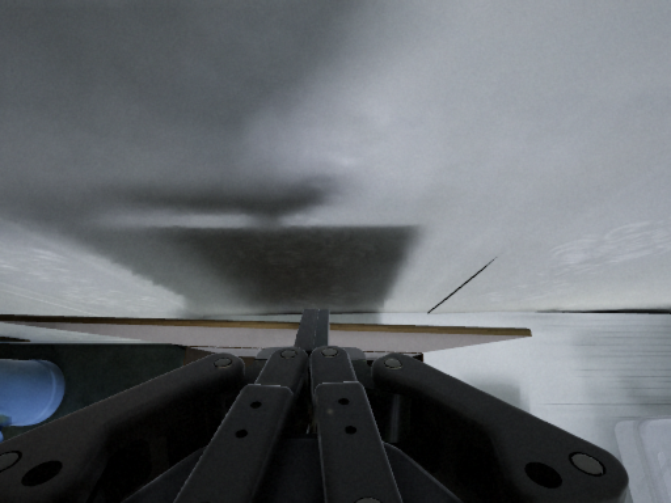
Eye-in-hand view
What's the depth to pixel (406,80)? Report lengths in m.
about 0.136 metres
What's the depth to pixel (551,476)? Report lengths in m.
about 0.069 metres
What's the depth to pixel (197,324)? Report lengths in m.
about 0.177 metres
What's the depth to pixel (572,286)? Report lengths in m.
about 0.446 metres
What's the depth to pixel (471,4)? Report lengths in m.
about 0.109 metres
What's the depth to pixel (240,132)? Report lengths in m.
about 0.163 metres
